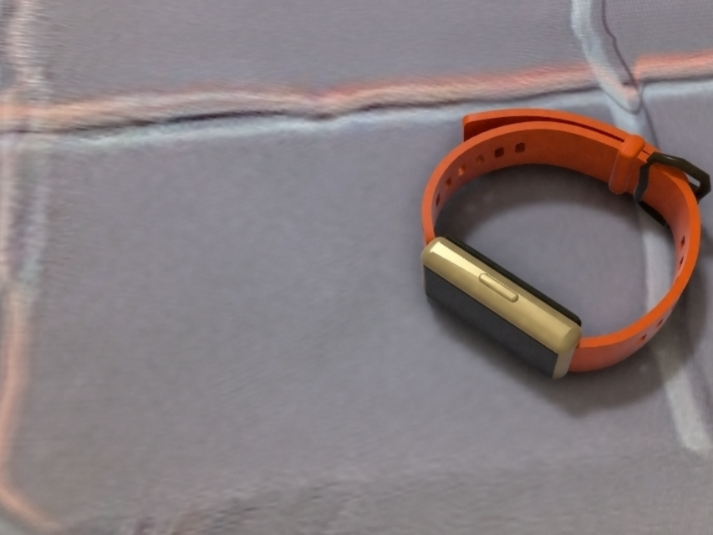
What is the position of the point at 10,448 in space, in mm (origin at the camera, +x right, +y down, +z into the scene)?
(-88, 46, 242)

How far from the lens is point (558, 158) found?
258mm

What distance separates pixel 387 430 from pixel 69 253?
0.10 meters

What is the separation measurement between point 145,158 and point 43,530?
105 mm

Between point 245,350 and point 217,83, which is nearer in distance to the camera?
point 245,350

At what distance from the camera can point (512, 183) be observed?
0.863 ft

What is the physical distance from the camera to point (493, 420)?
0.23 meters

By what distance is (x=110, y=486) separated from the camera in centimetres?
23.5

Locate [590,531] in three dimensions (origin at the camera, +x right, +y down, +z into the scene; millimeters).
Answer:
(54, 61, 217)

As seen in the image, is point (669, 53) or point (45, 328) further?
point (669, 53)

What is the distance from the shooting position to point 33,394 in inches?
9.76

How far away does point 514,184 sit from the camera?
263 millimetres

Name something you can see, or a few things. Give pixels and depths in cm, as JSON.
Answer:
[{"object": "orange smart watch", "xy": [548, 349], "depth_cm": 22.1}]

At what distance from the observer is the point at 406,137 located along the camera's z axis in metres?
0.27

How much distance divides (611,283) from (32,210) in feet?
0.53

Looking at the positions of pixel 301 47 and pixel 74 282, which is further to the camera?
pixel 301 47

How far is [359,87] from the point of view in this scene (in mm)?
281

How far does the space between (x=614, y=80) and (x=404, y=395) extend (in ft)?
0.37
